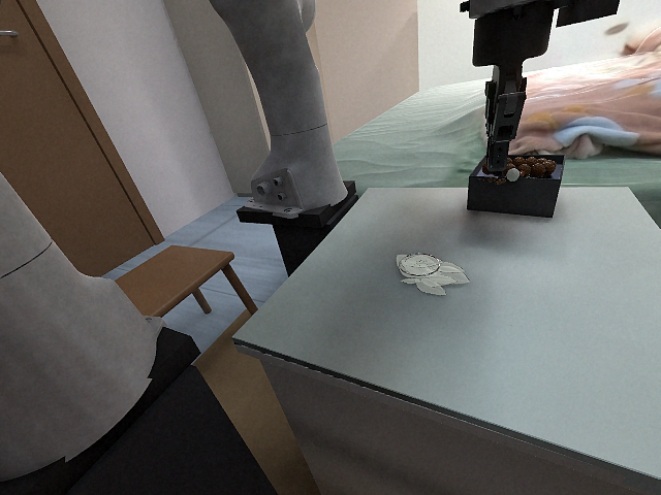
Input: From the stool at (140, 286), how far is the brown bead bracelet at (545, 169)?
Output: 88.5 cm
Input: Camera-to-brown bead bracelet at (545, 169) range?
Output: 41.9 cm
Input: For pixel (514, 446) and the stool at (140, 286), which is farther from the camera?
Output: the stool at (140, 286)
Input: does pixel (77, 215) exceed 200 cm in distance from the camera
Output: nope
